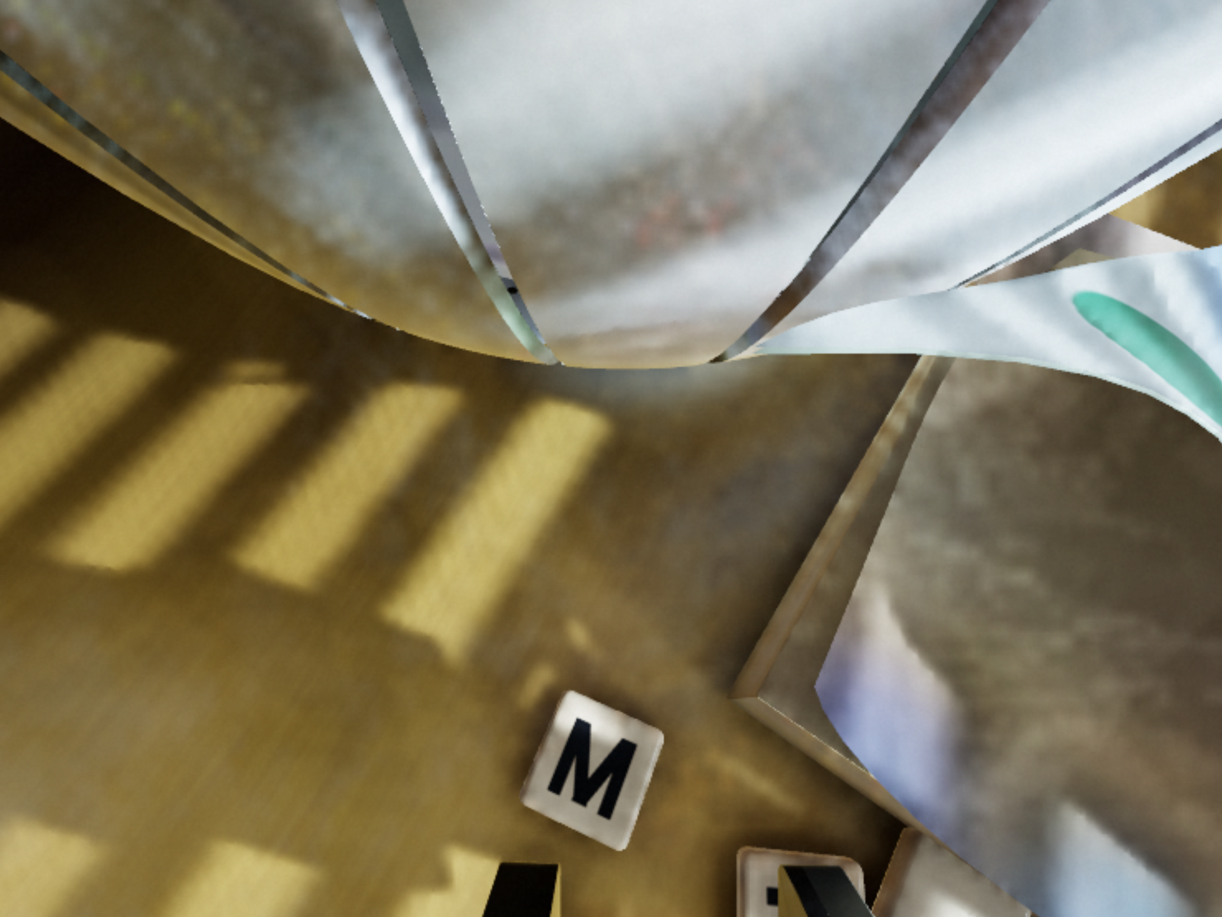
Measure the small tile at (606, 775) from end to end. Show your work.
Physical size ~ 1.9 cm
Edges: (539, 746), (645, 792)
Apparent size = sqrt((645 - 539)**2 + (792 - 746)**2) = 116 px
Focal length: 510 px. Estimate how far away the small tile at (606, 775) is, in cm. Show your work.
Distance from the camera = focal length * physical size / apparent size = 510 * 1.9 / 116 = 8.4 cm
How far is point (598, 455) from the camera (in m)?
0.11
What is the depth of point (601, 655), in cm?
9.3
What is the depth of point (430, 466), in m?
0.11
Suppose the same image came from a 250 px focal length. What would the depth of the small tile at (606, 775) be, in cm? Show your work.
Distance from the camera = focal length * physical size / apparent size = 250 * 1.9 / 116 = 4.1 cm
